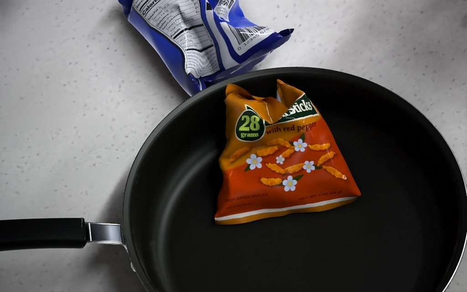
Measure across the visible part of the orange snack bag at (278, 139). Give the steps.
Physical size ≈ 9.8 cm
Edges: (274, 98), (288, 213)
Size in pixels = √((288 − 274)² + (213 − 98)²) = 116 px
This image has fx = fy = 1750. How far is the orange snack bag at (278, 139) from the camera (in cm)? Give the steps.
Distance from the camera = focal length × physical size ÷ size in pixels = 1750 × 9.8 ÷ 116 = 147.8 cm
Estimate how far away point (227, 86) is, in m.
1.463
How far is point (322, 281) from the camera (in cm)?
143.2
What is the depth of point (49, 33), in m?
1.590
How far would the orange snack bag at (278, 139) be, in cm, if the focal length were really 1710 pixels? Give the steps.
Distance from the camera = focal length × physical size ÷ size in pixels = 1710 × 9.8 ÷ 116 = 144.5 cm
